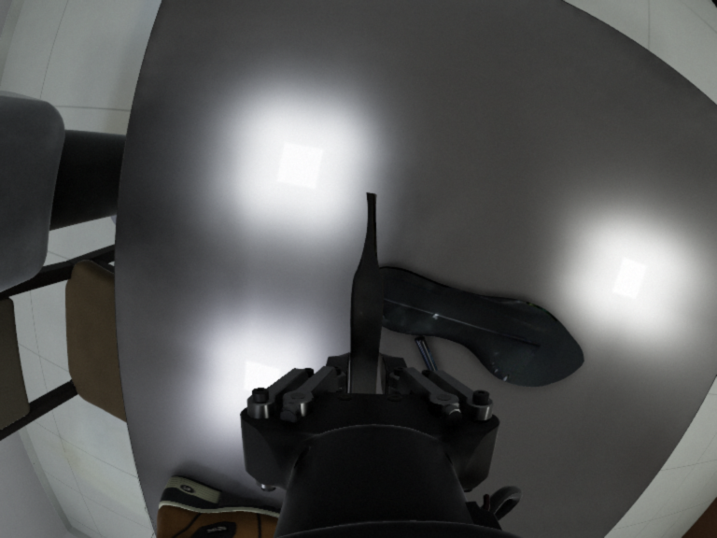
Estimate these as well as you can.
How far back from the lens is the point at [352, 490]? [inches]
The depth is 2.4 inches.

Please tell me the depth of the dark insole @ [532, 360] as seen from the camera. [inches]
13.4 inches or so.

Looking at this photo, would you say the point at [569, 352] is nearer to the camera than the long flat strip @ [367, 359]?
no

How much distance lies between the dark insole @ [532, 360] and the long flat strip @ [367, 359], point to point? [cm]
I'd say 21.8 centimetres.

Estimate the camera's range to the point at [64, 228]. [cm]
Approximately 110.7 centimetres.

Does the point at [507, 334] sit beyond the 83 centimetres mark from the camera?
no

